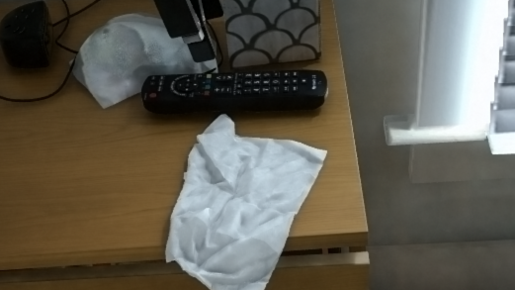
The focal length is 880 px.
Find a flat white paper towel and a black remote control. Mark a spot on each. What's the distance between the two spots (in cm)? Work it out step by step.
Flat white paper towel: at (237, 256), depth ≈ 87.0 cm
Black remote control: at (291, 87), depth ≈ 100.4 cm
Gap in the image plane ≈ 19.8 cm
Depth gap = 100.4 − 87.0 = 13.4 cm
Total distance = √(gap in the image plane² + depth gap²) = √(19.8² + 13.4²) = 23.9 cm
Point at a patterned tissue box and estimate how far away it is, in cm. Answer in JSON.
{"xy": [290, 23], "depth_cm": 103.8}
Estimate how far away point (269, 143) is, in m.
0.98
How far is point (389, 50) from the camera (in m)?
1.33
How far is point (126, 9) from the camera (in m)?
1.20
